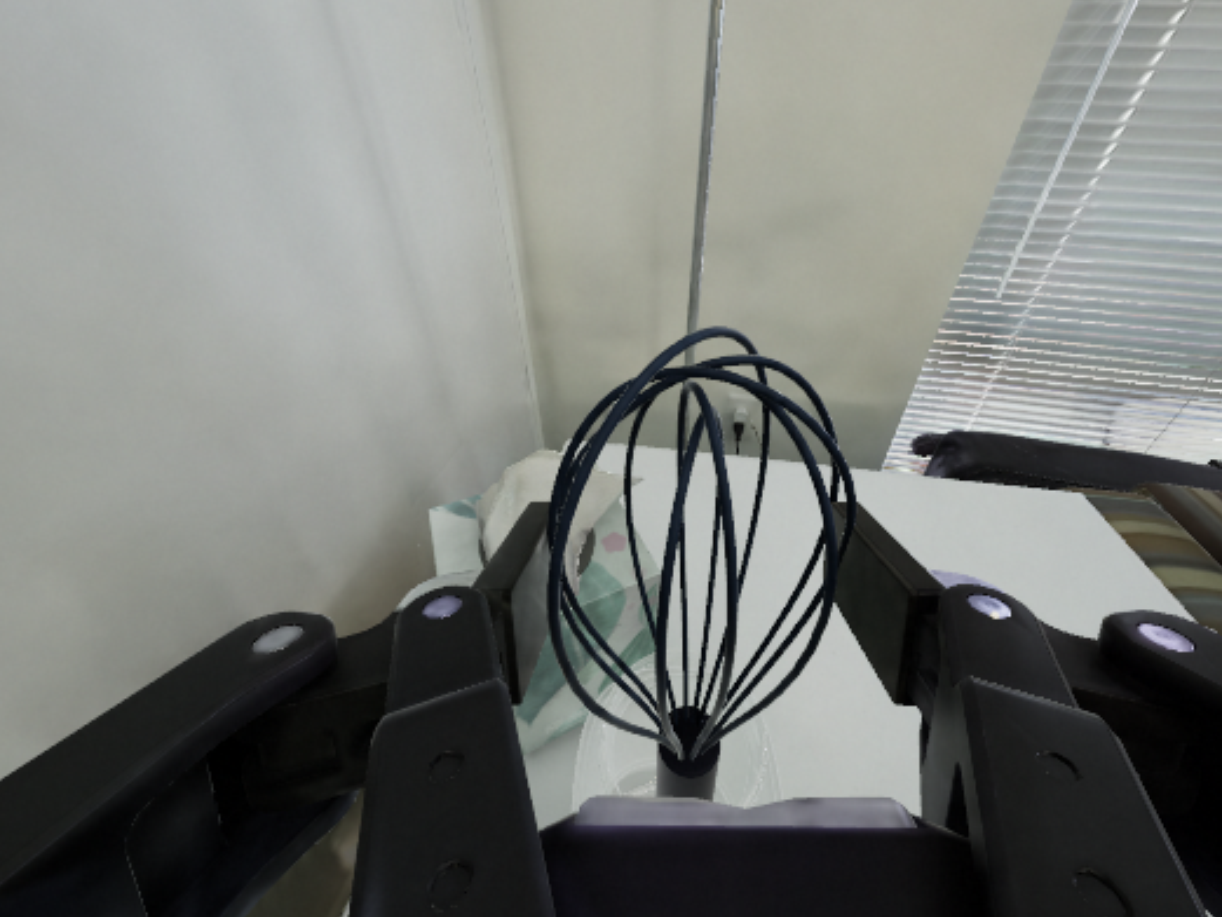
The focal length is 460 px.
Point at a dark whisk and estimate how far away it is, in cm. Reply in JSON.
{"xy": [686, 730], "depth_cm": 15.5}
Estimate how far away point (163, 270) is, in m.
0.311
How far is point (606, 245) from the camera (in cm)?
82.2
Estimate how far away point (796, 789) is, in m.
0.288
